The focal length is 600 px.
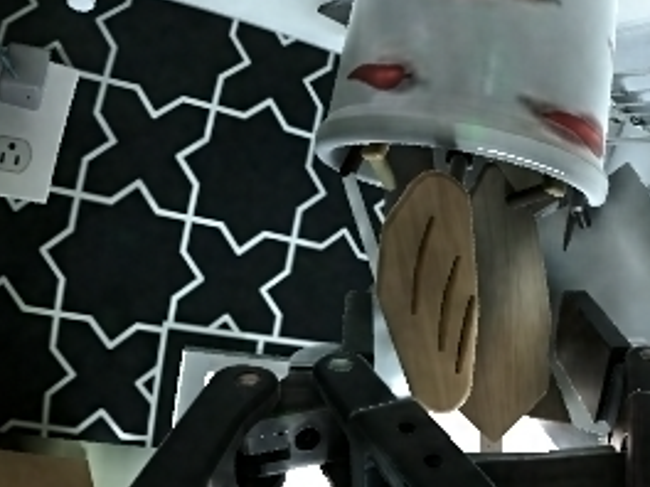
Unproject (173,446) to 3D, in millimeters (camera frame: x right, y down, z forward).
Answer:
(-26, 34, 94)

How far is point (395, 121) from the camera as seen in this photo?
22.6 cm

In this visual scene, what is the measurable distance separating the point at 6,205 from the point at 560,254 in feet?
1.46

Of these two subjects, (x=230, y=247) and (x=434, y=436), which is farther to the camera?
(x=230, y=247)

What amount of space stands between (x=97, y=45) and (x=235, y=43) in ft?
0.44

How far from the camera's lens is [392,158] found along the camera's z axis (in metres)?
0.28

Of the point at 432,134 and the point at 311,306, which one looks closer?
the point at 432,134

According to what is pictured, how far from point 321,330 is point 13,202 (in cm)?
32.9

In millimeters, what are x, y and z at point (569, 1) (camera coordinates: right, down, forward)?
(102, -105, 225)

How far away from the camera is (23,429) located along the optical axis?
1.583 ft

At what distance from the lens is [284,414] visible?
113mm

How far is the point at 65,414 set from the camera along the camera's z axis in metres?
0.50

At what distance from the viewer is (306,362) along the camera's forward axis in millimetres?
129

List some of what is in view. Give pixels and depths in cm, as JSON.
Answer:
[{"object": "wooden slotted spoon", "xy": [432, 276], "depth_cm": 19.1}]

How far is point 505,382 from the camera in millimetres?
253

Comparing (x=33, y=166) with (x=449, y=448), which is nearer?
(x=449, y=448)

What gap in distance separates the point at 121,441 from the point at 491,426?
1.309 ft

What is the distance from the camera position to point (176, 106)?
537mm
